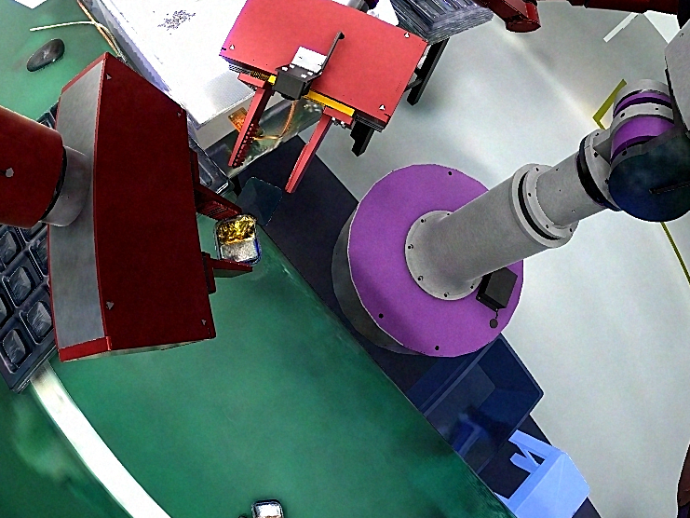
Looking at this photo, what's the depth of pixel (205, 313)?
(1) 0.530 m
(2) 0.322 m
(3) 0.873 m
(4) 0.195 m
4

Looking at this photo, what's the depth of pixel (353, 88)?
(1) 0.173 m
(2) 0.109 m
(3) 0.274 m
3

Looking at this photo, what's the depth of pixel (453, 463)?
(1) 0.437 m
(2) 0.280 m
1

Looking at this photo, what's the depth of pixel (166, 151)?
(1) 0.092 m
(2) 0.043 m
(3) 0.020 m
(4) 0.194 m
4

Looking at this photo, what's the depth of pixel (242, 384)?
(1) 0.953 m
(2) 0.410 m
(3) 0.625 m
2

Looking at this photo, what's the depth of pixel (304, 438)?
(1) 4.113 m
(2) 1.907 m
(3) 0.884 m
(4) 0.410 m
4

